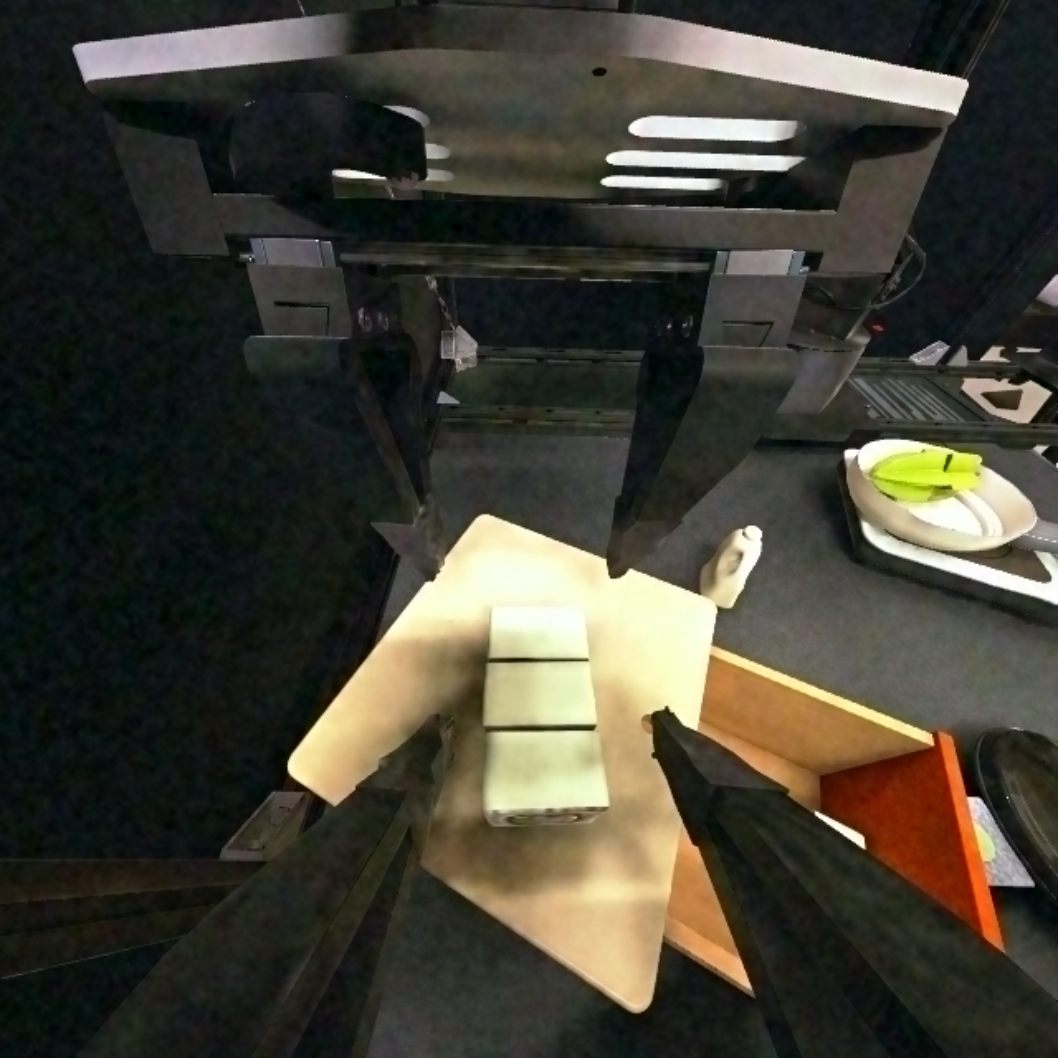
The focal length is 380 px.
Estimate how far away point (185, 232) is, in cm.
7.4
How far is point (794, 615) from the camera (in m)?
0.31
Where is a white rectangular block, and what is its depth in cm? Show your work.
Position in the image: (571, 701)
Edge pixels: (483, 698), (593, 695)
Apparent span = sqrt((593 - 483)**2 + (698 - 695)**2) = 110 px
Actual span ~ 3.7 cm
Depth = focal length * actual span / apparent span = 380 * 3.7 / 110 = 12.8 cm
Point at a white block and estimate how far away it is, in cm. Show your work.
Position in the image: (536, 777)
Edge pixels: (482, 778), (606, 778)
Apparent span = 606 - 482 = 124 px
Actual span ~ 3.7 cm
Depth = focal length * actual span / apparent span = 380 * 3.7 / 124 = 11.3 cm
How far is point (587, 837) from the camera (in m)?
0.13
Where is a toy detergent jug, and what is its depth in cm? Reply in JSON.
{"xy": [719, 581], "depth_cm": 29.4}
